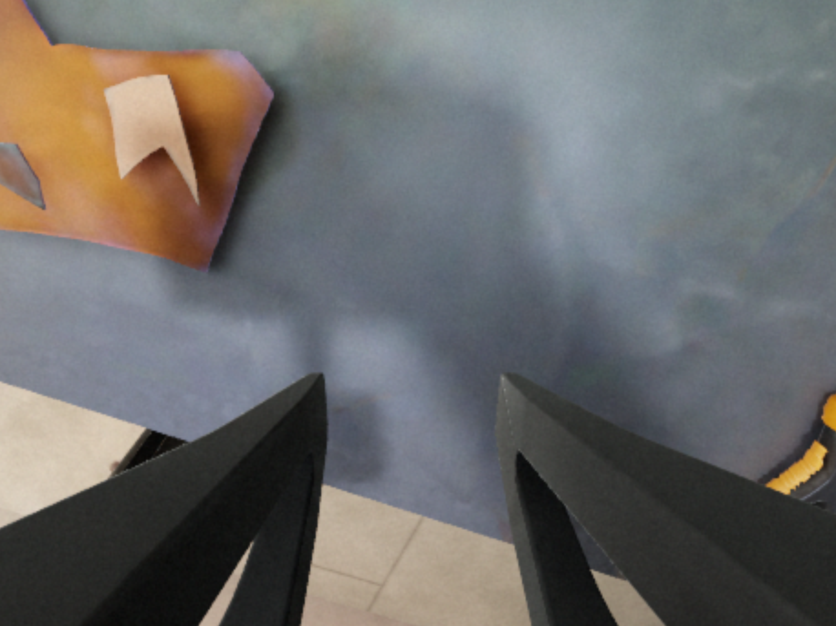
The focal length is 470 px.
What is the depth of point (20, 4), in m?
0.137
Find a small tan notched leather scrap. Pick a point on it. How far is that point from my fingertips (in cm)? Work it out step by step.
Where the fingertips would meet: at (412, 402), depth ≈ 9.0 cm
Small tan notched leather scrap: at (154, 112), depth ≈ 14.5 cm
Forward = object depth − fingertip depth = 14.5 − 9.0 = 5.5 cm
Right of the fingertips ≈ -7.8 cm
Down from the fingertips ≈ -7.5 cm
Distance = √(forward² + right² + down²) = √(5.5² + (-7.8)² + (-7.5)²) = 12.1 cm
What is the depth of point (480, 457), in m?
0.202
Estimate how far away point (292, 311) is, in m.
0.177
